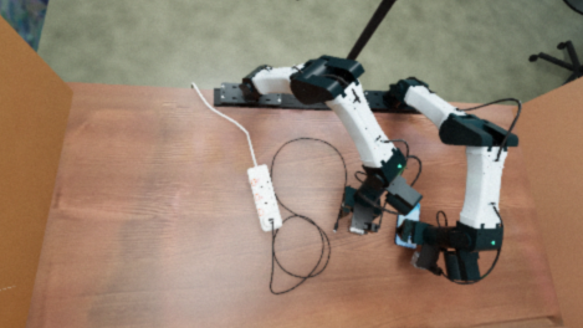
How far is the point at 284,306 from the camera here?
2.542 ft

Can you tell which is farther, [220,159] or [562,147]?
[562,147]

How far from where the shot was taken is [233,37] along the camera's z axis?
1.81 metres

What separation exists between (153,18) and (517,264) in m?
2.31

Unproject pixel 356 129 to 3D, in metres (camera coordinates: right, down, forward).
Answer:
(0.129, -0.069, 0.536)

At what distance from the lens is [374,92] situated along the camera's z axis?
0.96 metres

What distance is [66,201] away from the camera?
0.74 meters

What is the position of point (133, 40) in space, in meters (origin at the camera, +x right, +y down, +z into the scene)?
(-1.022, -0.800, 1.674)

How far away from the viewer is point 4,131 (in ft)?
1.90

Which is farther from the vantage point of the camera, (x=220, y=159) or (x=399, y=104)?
(x=399, y=104)

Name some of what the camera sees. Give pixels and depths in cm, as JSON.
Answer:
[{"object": "white socket strip", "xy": [266, 198], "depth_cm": 81.5}]

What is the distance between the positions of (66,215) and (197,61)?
1.28 metres

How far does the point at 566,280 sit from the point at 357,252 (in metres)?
0.72

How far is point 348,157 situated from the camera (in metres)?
0.93

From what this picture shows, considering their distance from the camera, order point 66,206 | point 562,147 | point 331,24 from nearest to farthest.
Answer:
1. point 66,206
2. point 562,147
3. point 331,24

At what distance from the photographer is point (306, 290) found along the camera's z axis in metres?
0.80

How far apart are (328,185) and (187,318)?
22.39 inches

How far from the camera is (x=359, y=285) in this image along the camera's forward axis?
83.0 cm
